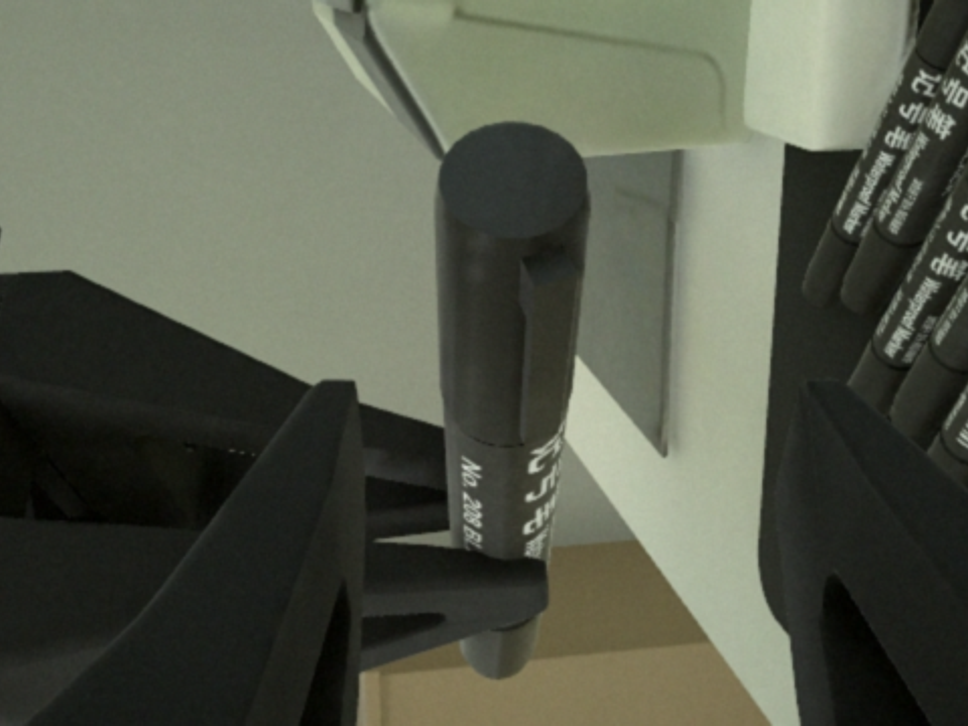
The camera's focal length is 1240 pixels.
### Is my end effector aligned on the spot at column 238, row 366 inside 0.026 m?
no

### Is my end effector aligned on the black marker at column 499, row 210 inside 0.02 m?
yes

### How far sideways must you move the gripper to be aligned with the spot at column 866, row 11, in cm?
9.7 cm right

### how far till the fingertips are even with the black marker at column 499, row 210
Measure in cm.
2.0 cm

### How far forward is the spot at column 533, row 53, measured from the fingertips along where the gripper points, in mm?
314 mm

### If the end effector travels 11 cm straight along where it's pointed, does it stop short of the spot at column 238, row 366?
no

